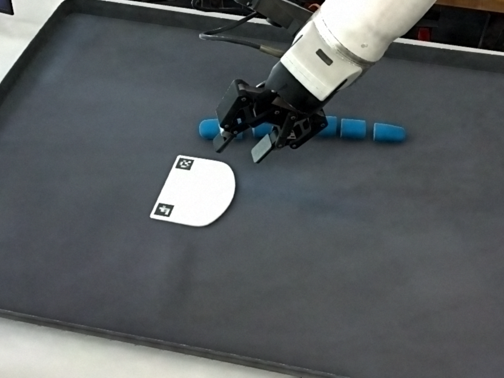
Prompt: Could you tell me the width of the white flat plate, in centimeters? Round it. Answer in JSON.
Response: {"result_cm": 9}

